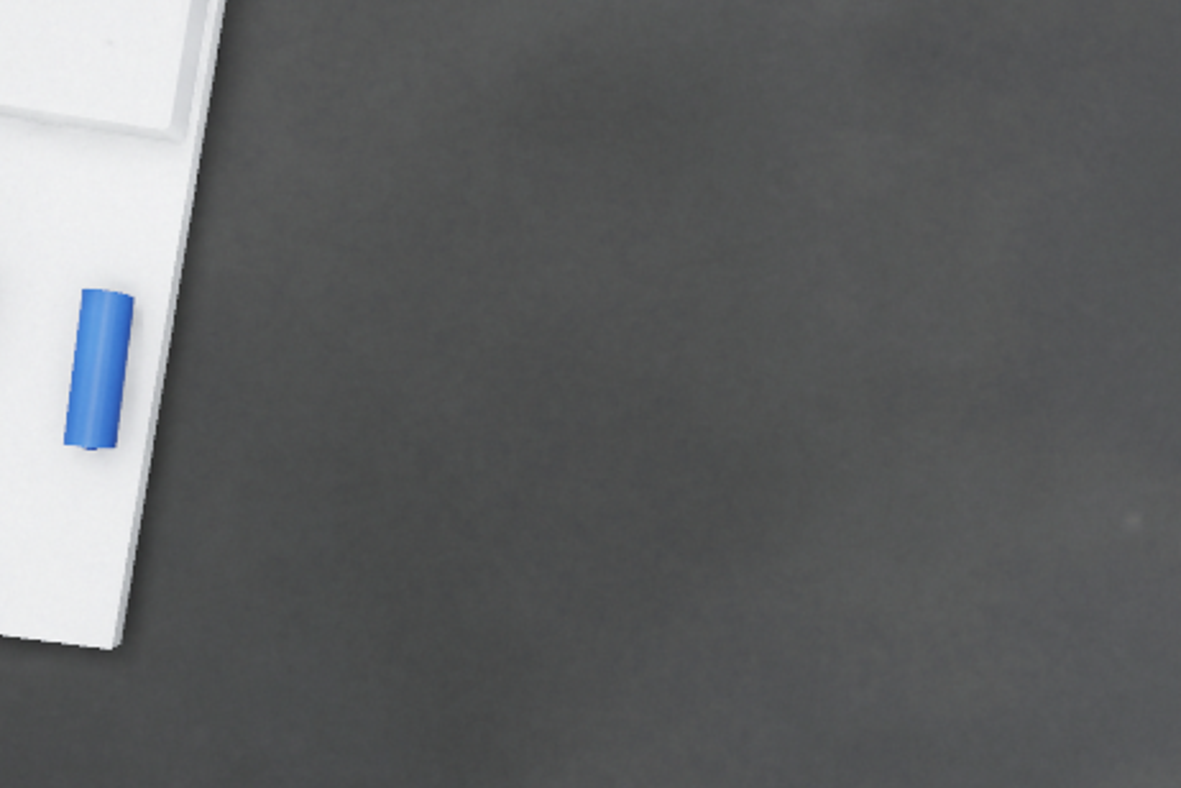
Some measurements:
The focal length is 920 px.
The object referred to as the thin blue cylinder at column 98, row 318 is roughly five centimetres long.
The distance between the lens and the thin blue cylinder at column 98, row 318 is twenty-eight centimetres.
